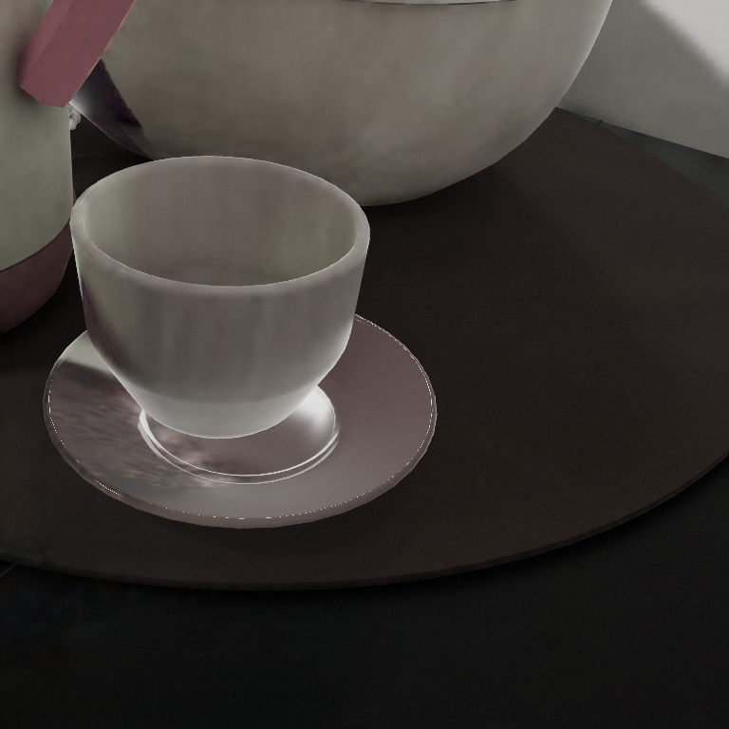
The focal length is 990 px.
how far away is the cup at (x=278, y=275) from the camera in this shot
Reply in plain English.
In this image, the depth of the cup at (x=278, y=275) is roughly 26.5 cm.
Would you say the surface at (x=522, y=35) is behind the surface at (x=104, y=513), depth-wise, from the camera's view? (Y/N)
Y
Does the surface at (x=446, y=30) appear deeper in the image than the surface at (x=204, y=397)? (Y/N)
Y
How far apart are the cup at (x=278, y=275) and the surface at (x=476, y=701) in real space, point to point? Reply in plain English.
The direct distance between the cup at (x=278, y=275) and the surface at (x=476, y=701) works out to 12.2 cm.
So how far away from us is the surface at (x=588, y=300) in this picture? Reply in plain English.
Judging by eye, the surface at (x=588, y=300) is 32.6 cm from the camera.
Which one is less deep in the scene, the surface at (x=522, y=343) or the surface at (x=476, y=701)? Reply in plain English.
Of the surface at (x=522, y=343) and the surface at (x=476, y=701), nearest the camera position is the surface at (x=476, y=701).
